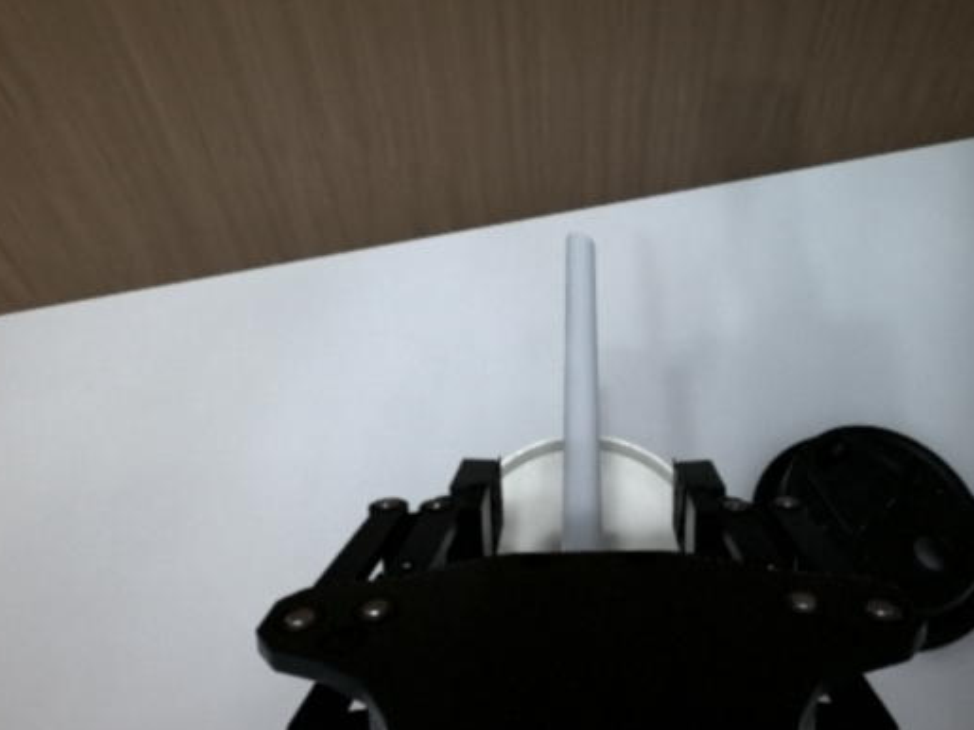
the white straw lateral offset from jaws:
0.2 centimeters to the left.
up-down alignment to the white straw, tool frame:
1.8 centimeters up.
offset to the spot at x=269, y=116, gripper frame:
14.1 centimeters to the left; 9.7 centimeters up; 19.1 centimeters forward.
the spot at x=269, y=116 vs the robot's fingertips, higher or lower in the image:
Higher.
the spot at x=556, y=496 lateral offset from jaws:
0.8 centimeters to the left.
